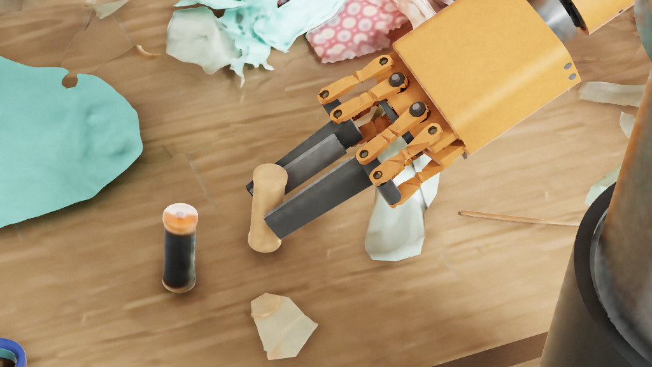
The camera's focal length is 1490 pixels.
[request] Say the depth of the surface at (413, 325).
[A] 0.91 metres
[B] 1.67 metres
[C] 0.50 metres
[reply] [A] 0.91 metres
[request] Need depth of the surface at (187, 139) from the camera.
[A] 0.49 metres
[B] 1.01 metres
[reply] [B] 1.01 metres
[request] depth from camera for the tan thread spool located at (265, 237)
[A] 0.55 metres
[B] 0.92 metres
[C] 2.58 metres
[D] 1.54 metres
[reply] [B] 0.92 metres
